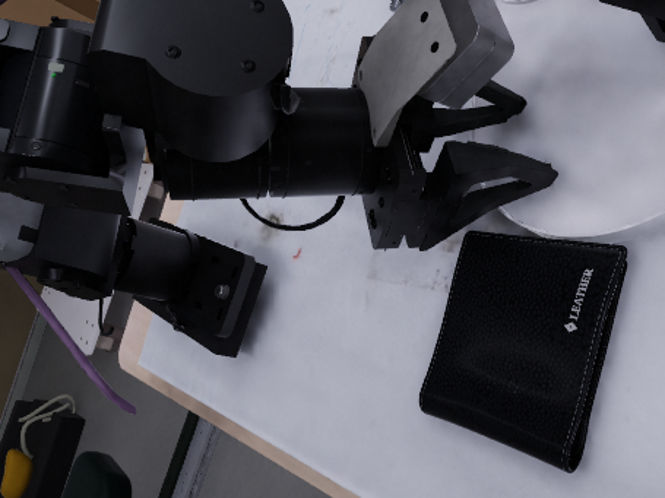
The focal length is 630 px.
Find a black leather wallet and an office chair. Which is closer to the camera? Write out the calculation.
Black leather wallet: at (493, 352), depth ≈ 34.8 cm
Office chair: at (104, 497), depth ≈ 52.4 cm
Depths: 34.8 < 52.4
Closer: black leather wallet
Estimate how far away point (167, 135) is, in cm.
26.7
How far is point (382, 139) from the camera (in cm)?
30.2
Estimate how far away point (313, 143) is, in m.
0.31
